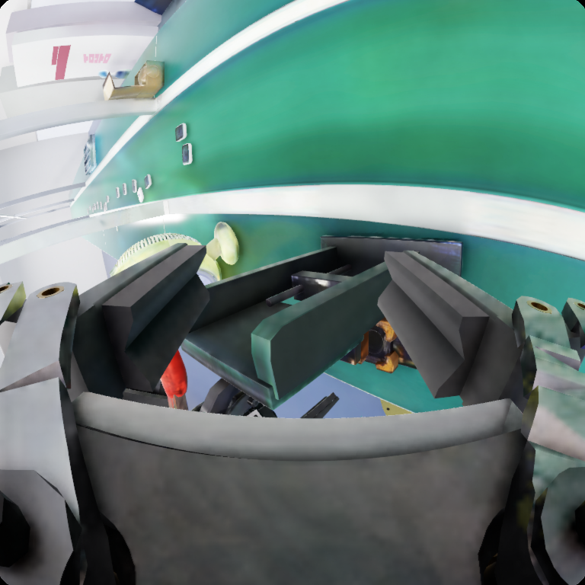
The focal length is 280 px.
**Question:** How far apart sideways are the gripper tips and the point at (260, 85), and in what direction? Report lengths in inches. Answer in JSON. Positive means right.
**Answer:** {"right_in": -2.0}

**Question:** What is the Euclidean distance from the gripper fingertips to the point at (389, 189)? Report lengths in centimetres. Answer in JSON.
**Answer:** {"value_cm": 23.3}

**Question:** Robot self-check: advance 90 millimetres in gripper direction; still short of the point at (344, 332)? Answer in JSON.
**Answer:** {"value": false}

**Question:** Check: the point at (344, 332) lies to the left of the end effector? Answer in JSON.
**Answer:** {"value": false}

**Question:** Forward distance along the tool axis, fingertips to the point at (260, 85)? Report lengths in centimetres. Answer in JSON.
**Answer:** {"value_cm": 34.9}

